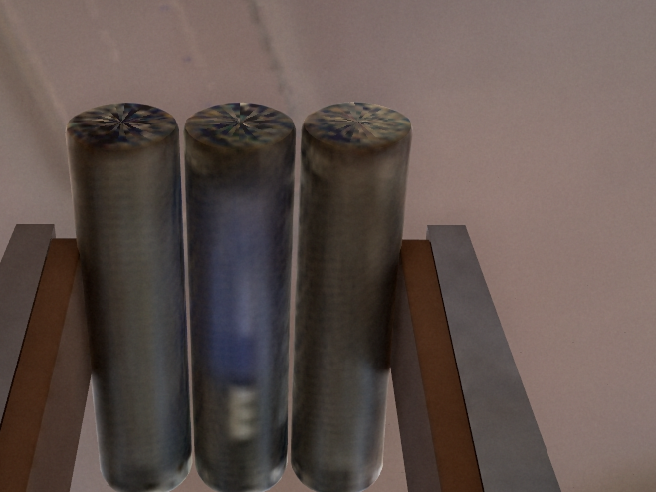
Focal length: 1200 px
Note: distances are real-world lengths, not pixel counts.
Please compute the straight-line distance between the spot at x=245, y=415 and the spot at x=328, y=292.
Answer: about 1.7 centimetres
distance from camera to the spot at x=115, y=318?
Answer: about 11.5 centimetres
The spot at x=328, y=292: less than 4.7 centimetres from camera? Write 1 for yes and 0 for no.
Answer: 0
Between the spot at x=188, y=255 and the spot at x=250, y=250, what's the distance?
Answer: about 0.8 centimetres
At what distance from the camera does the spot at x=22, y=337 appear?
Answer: about 10.2 centimetres
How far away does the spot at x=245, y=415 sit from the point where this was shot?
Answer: about 12.2 centimetres
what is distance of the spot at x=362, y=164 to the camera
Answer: about 10.7 centimetres
